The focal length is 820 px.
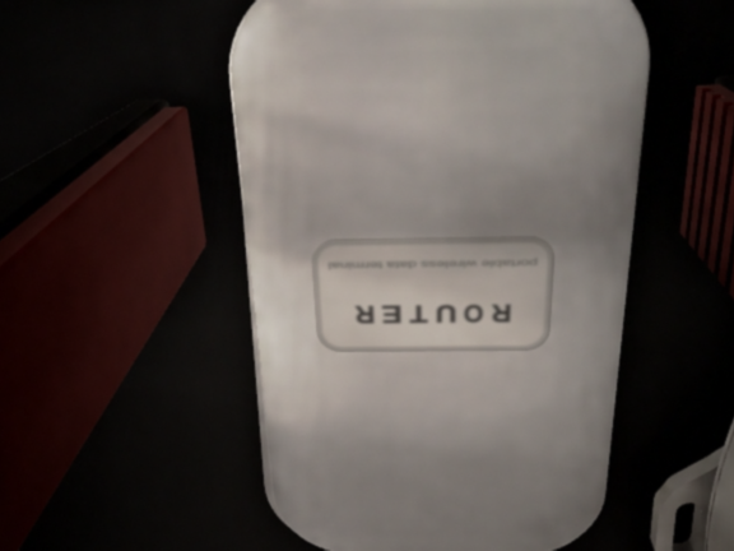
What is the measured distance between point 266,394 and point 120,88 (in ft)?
0.191

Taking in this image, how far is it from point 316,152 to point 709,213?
0.188ft

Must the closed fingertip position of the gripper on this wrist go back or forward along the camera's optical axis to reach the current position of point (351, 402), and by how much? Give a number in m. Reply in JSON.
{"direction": "forward", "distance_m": 0.023}

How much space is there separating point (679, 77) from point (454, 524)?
8.9 cm

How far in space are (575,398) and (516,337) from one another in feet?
0.054

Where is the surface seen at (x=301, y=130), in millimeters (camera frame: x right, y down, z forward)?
(-10, -22, 126)

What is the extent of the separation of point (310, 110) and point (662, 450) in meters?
0.092

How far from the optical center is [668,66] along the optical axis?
12.7 centimetres

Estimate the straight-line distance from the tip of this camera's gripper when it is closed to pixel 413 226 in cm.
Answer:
1.3

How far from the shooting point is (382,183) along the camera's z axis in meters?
0.129

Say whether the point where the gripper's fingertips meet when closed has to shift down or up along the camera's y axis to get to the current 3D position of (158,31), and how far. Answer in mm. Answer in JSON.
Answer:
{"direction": "up", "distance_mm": 20}

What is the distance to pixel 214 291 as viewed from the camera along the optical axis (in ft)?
0.481

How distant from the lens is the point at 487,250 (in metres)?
0.133

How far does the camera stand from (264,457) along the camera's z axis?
0.159 metres

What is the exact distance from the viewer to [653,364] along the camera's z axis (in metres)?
0.148

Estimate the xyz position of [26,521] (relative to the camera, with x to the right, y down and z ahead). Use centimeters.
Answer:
(-2.8, 2.0, 6.7)

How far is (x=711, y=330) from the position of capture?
0.145 metres

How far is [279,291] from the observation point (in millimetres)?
138

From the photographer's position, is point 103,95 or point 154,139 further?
point 103,95

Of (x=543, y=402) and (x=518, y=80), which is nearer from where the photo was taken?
(x=518, y=80)

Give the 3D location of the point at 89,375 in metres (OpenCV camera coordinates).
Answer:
(-0.027, 0.010, 0.080)

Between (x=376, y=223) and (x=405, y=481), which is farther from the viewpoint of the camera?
(x=405, y=481)

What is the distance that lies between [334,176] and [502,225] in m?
0.028

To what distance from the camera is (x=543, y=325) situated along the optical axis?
5.42 inches

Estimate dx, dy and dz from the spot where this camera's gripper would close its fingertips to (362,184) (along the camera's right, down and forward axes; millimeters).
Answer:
(-11, 3, 6)

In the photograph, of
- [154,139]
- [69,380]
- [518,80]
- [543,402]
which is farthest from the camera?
[543,402]

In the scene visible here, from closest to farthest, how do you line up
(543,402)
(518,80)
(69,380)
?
1. (69,380)
2. (518,80)
3. (543,402)
